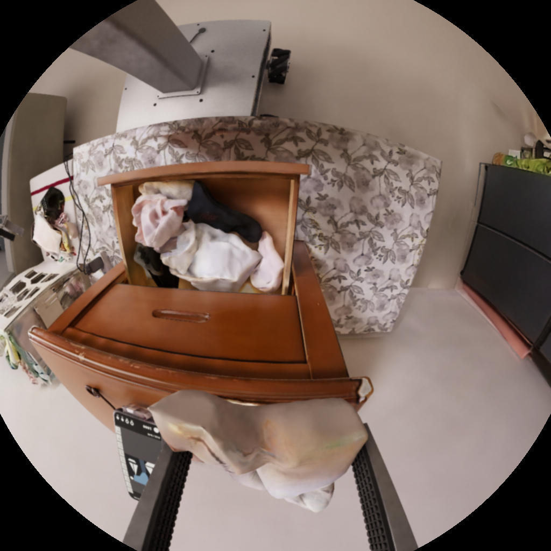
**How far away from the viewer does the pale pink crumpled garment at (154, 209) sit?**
32.9 cm

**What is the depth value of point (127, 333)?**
25.8 cm

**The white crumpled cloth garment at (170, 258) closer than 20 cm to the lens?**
nope

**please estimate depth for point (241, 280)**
43.5 cm

